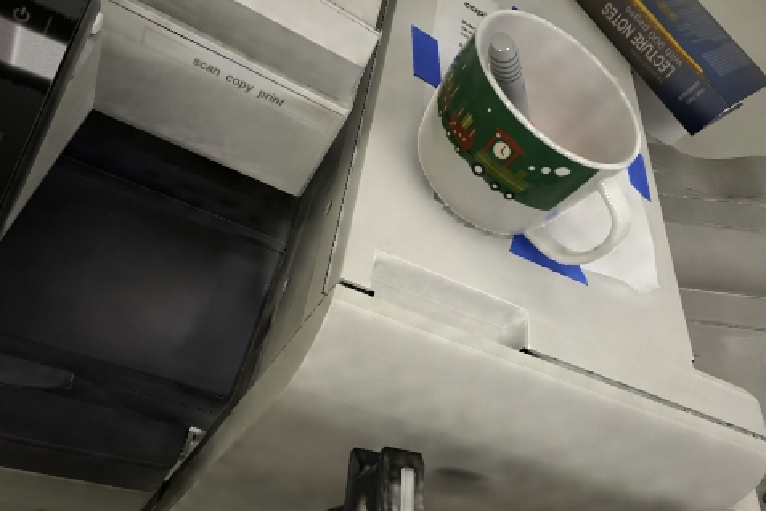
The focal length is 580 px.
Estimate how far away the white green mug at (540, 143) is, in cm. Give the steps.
Physical size ≈ 13.5 cm
Endpoints: (496, 232), (588, 50)
Size in the image = √((588 − 496)² + (232 − 50)²) = 204 px
Depth = focal length × physical size / size in the image = 580 × 13.5 / 204 = 38.4 cm
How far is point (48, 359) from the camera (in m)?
0.386
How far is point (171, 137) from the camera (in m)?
0.373
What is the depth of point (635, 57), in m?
0.626
